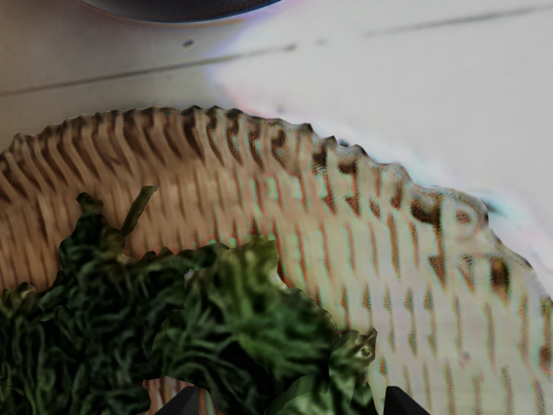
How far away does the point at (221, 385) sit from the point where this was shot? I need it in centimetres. 22.4 cm
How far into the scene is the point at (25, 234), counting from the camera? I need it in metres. 0.271 m
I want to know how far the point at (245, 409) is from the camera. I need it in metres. 0.222 m
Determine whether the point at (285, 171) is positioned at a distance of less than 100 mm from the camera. no
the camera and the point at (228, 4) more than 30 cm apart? no
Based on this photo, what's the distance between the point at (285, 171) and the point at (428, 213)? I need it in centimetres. 7.1 cm
